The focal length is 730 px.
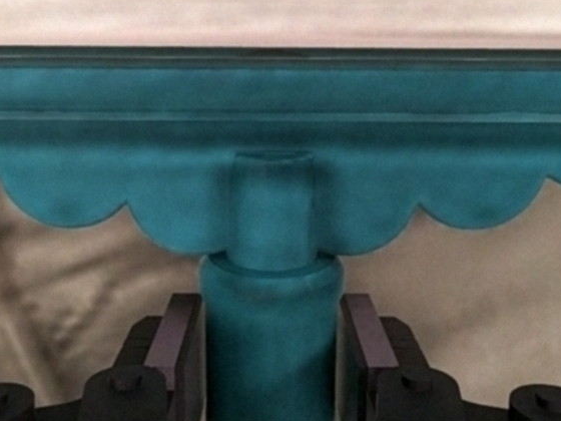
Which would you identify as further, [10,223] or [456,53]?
[10,223]

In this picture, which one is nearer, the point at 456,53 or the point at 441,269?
the point at 456,53

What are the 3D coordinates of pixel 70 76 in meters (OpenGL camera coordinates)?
(-0.032, 0.020, -0.108)

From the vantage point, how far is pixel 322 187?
0.128m

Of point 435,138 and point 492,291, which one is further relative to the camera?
point 492,291

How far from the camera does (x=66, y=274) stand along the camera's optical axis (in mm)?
164

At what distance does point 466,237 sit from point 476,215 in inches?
1.51

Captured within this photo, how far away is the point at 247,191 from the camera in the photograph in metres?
0.124

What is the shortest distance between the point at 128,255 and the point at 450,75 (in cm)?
8.6

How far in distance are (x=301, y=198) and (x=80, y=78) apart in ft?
0.137

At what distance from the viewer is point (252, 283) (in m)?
0.124

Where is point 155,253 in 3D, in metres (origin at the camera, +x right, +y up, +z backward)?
(-0.028, -0.009, -0.164)

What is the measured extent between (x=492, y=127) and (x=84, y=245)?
9.1 cm

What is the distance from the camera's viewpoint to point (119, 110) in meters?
0.111

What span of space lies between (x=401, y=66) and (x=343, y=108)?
1.1 centimetres

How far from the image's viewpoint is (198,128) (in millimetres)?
124

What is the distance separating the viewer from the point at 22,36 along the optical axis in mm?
114

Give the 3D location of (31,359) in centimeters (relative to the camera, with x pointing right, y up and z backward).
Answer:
(-5.7, -3.4, -16.9)

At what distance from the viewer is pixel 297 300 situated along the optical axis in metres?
0.124

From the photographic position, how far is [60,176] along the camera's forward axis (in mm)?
126

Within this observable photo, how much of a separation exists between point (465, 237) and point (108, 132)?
86 mm
